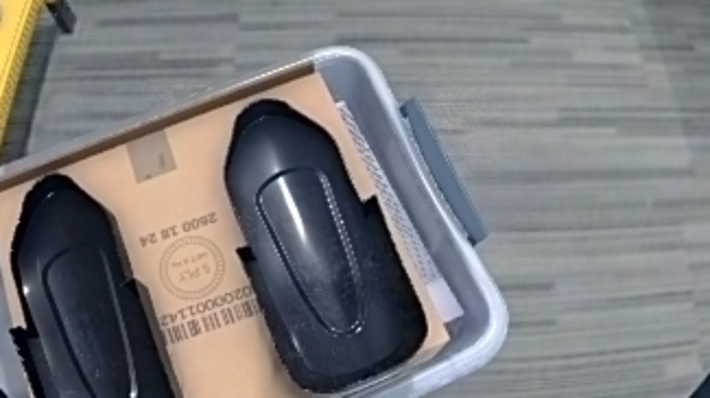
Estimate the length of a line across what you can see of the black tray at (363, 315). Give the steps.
True size ≈ 14.7 cm
Edges: (244, 269), (383, 212)
Size in pixels = √((383 - 244)² + (269 - 212)²) = 150 px
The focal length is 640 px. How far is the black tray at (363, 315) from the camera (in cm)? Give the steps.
Depth = focal length × true size / size in pixels = 640 × 14.7 / 150 = 62.7 cm
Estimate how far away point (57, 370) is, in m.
0.576
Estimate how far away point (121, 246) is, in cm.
61.8
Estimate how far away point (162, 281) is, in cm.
63.0
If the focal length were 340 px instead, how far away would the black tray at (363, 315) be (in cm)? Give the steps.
Depth = focal length × true size / size in pixels = 340 × 14.7 / 150 = 33.3 cm
